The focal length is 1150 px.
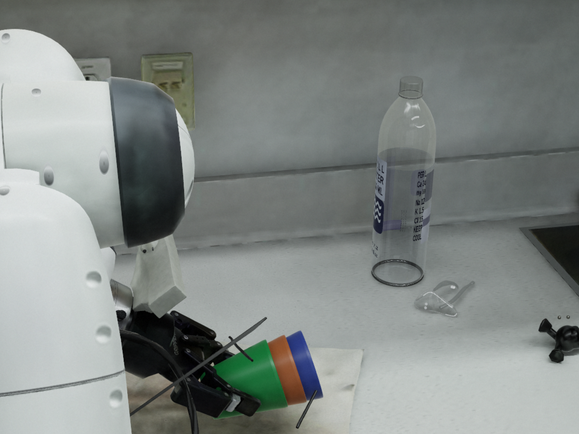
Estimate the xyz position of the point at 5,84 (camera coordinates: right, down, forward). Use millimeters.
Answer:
(-171, -80, 695)

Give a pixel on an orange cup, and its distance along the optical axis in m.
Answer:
(291, 379), 1.232 m

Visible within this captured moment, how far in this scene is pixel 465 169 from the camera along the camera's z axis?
175.5 cm

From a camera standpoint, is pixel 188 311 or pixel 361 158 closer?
pixel 188 311

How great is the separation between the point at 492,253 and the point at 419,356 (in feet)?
1.003

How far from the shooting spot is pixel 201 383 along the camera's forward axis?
1.214 metres

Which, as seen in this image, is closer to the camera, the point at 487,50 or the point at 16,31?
the point at 16,31

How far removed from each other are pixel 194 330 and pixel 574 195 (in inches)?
31.02

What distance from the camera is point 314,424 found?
132.5cm

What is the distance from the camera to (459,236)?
174.7cm

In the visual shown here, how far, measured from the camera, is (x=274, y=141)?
1680 millimetres

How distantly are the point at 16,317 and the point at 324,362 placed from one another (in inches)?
34.83

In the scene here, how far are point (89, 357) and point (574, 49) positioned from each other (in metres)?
1.293

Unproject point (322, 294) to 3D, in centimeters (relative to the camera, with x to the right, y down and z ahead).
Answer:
(4.6, 10.7, 158.6)

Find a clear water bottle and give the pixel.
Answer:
[400, 169]

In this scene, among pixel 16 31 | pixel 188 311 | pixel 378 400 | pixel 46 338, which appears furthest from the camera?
pixel 188 311

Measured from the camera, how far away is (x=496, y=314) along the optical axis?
1.550 meters

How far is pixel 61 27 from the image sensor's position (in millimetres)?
1531

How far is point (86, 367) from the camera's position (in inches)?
23.10
